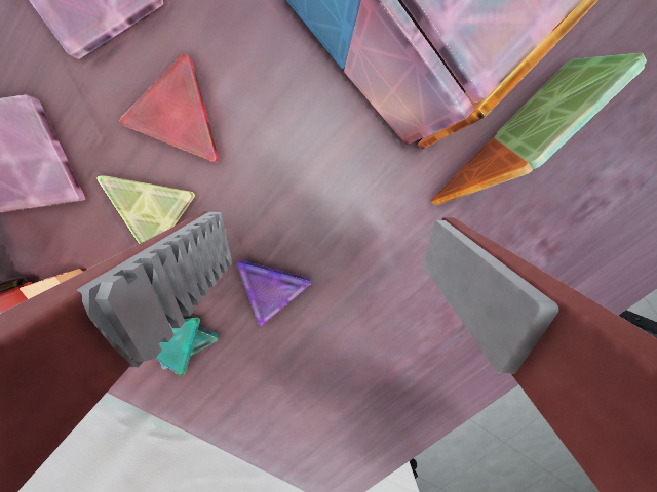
[request] Quick one: depth of the purple triangle tile @ (259, 282)?
A. 20.0 cm B. 32.7 cm
[reply] A
[request] Quick one: depth of the yellow triangle tile @ (169, 204)?
A. 17.5 cm B. 11.4 cm C. 7.4 cm
[reply] A
[request] Quick one: depth of the spot at (654, 171)?
A. 53.9 cm B. 19.8 cm C. 32.7 cm D. 88.9 cm
[reply] B
[request] Quick one: depth of the spot at (279, 25)?
A. 4.1 cm B. 7.9 cm C. 15.1 cm
[reply] C
[request] Quick one: depth of the red triangle tile @ (159, 107)?
A. 44.9 cm B. 26.4 cm C. 15.5 cm
[reply] C
[request] Quick one: depth of the spot at (651, 8)?
A. 10.6 cm B. 16.1 cm
[reply] B
[request] Of the spot at (293, 447) and the spot at (240, 281), which one is farther from the camera?
A. the spot at (240, 281) B. the spot at (293, 447)
[reply] B
[request] How far does the camera sit from the spot at (85, 41)?
A. 14.2 cm B. 10.0 cm C. 5.0 cm D. 7.1 cm
[reply] A
